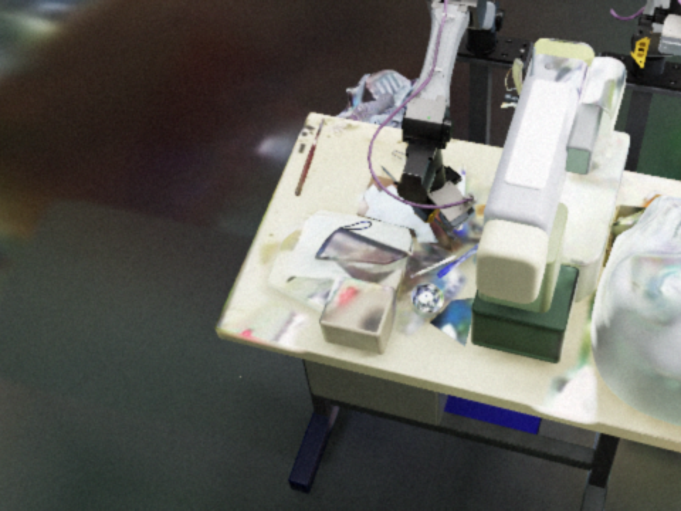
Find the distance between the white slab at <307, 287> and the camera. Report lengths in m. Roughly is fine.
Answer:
That's 2.0 meters.
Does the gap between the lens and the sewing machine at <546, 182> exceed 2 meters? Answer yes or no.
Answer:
No.
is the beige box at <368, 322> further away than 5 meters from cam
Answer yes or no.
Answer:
No.
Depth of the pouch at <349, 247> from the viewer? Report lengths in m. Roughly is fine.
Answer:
Approximately 2.1 meters.
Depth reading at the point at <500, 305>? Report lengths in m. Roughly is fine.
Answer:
1.9 meters from the camera.
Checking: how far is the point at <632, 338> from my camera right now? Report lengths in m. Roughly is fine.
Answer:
The point at <632, 338> sits about 1.7 meters away.
